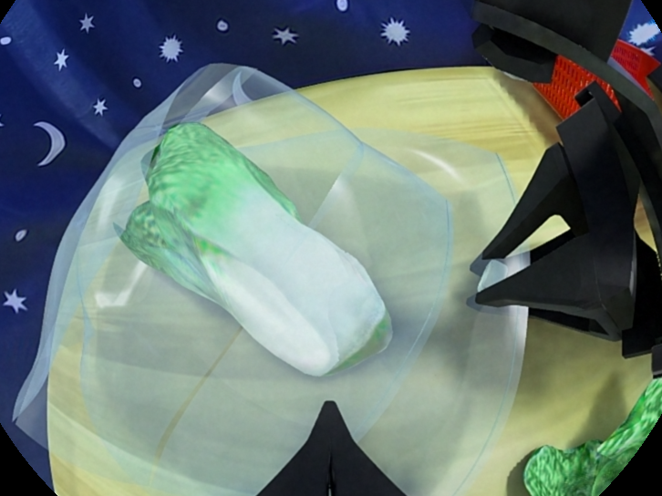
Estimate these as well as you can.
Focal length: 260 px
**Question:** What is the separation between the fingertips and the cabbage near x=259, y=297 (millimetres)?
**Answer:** Roughly 61 mm.

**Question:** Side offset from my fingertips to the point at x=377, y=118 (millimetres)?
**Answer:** Right by 50 mm.

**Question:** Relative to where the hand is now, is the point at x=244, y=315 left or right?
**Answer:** Left.

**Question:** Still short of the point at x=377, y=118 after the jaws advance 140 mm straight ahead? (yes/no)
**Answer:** Yes.

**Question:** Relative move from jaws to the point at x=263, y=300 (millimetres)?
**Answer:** Left by 27 mm / up by 52 mm / forward by 11 mm.

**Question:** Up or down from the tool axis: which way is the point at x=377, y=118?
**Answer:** Up.

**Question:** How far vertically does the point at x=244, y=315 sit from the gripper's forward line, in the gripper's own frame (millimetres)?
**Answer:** Up by 47 mm.

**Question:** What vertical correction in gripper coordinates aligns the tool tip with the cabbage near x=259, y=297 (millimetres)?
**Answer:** Up by 53 mm.

